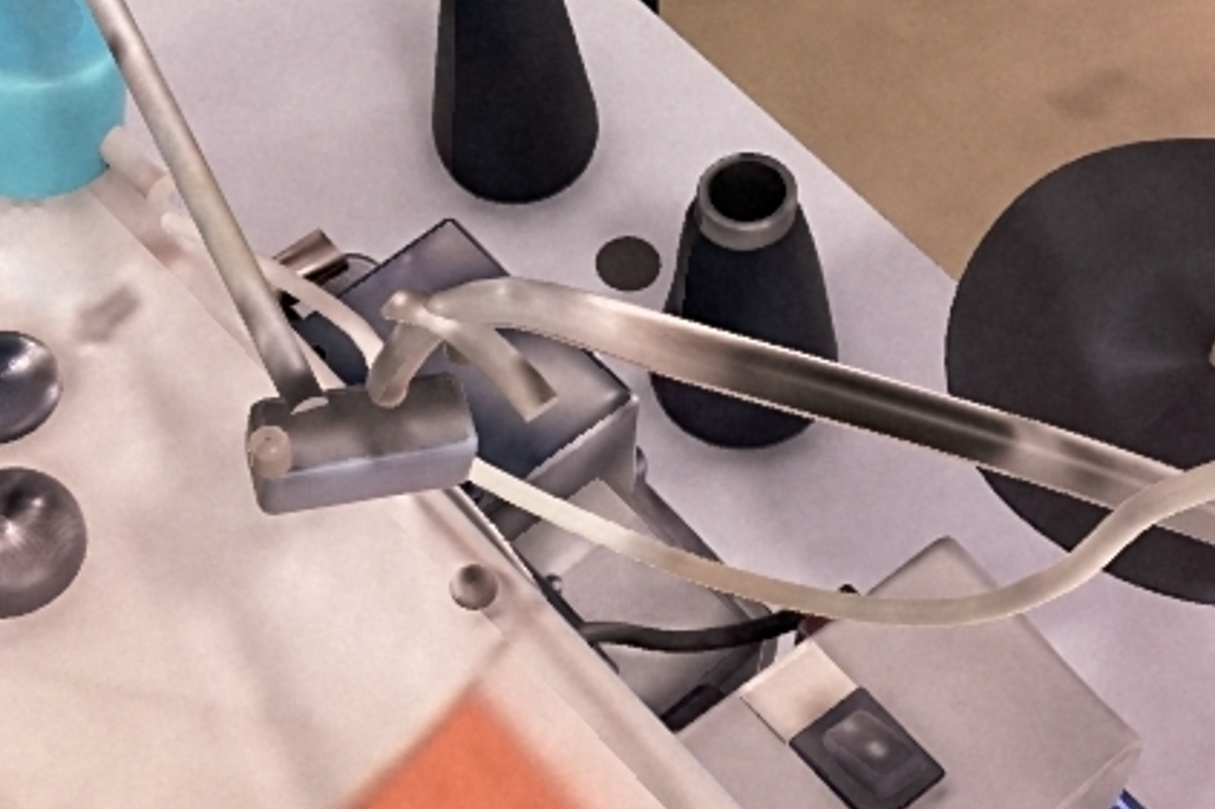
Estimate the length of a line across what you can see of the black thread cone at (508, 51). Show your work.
True size ≈ 4.8 cm
Edge pixels: (434, 51), (581, 51)
Apparent size = 581 - 434 = 147 px
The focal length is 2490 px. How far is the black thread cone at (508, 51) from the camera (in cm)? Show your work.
Distance = focal length · true size / apparent size = 2490 · 4.8 / 147 = 81.3 cm
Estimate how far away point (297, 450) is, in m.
0.394
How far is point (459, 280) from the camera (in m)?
0.634
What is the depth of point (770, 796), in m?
0.490
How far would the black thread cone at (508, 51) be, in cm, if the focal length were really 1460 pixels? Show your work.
Distance = focal length · true size / apparent size = 1460 · 4.8 / 147 = 47.7 cm
